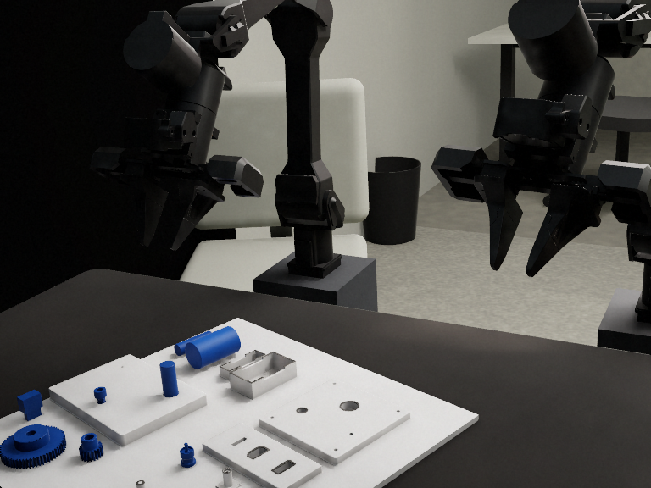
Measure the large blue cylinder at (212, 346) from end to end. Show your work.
Real size ≈ 6.6 cm
Opposite edges: (186, 359), (238, 335)
Size in the image = √((238 - 186)² + (359 - 335)²) = 57 px
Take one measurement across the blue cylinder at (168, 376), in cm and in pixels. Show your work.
Real size ≈ 3.9 cm
Opposite edges: (166, 361), (171, 397)
Size in the image = √((171 - 166)² + (397 - 361)²) = 36 px
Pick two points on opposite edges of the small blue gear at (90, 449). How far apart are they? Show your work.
Real size ≈ 2.6 cm
Opposite edges: (87, 433), (93, 460)
Size in the image = √((93 - 87)² + (460 - 433)²) = 28 px
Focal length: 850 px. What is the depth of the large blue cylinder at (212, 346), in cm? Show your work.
Depth = focal length × real size / size in the image = 850 × 6.6 / 57 = 98.4 cm
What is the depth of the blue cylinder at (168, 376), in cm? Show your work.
Depth = focal length × real size / size in the image = 850 × 3.9 / 36 = 92.1 cm
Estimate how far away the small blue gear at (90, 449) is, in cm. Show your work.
Depth = focal length × real size / size in the image = 850 × 2.6 / 28 = 78.9 cm
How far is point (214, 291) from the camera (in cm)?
122.6
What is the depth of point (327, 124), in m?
2.38
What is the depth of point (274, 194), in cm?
245.3
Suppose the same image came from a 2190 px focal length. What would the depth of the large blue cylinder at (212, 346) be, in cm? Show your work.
Depth = focal length × real size / size in the image = 2190 × 6.6 / 57 = 253.6 cm
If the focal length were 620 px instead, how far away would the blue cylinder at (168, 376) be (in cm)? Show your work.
Depth = focal length × real size / size in the image = 620 × 3.9 / 36 = 67.2 cm
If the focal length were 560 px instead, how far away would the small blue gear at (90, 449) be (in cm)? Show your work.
Depth = focal length × real size / size in the image = 560 × 2.6 / 28 = 52.0 cm
